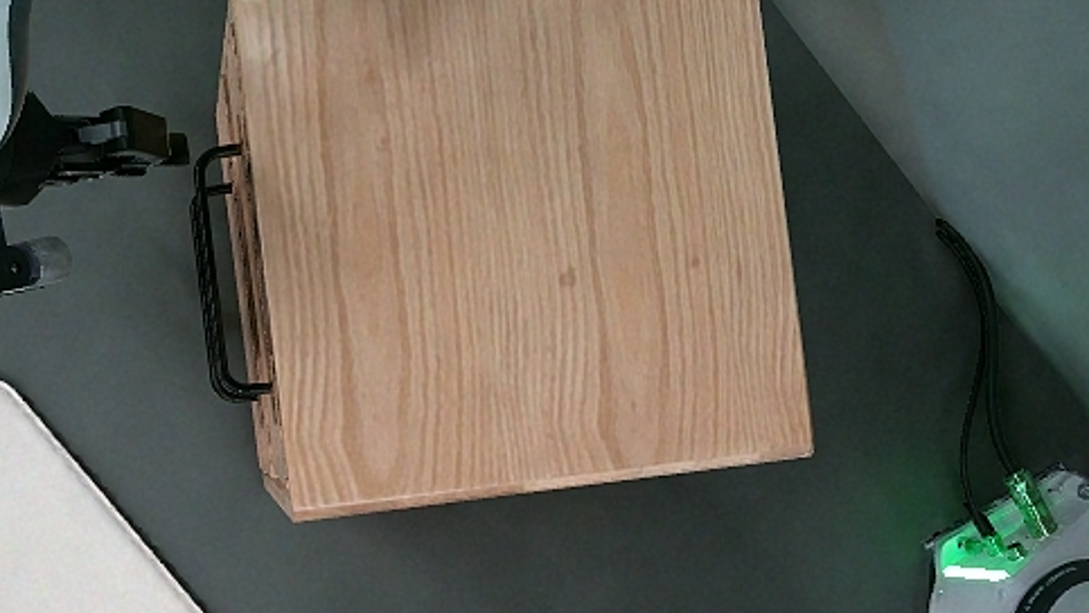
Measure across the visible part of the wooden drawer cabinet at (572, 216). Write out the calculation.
True size ~ 38.8 cm
Endpoints: (196, 264), (781, 190)
Size in the image = sqrt((781 - 196)**2 + (264 - 190)**2) = 590 px
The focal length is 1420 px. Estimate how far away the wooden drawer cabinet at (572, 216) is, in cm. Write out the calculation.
Distance from the camera = focal length * true size / size in the image = 1420 * 38.8 / 590 = 93.4 cm
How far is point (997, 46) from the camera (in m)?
1.12
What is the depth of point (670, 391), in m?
0.92
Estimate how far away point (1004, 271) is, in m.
1.30
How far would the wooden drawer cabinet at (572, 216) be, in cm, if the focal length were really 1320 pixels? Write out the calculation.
Distance from the camera = focal length * true size / size in the image = 1320 * 38.8 / 590 = 86.8 cm
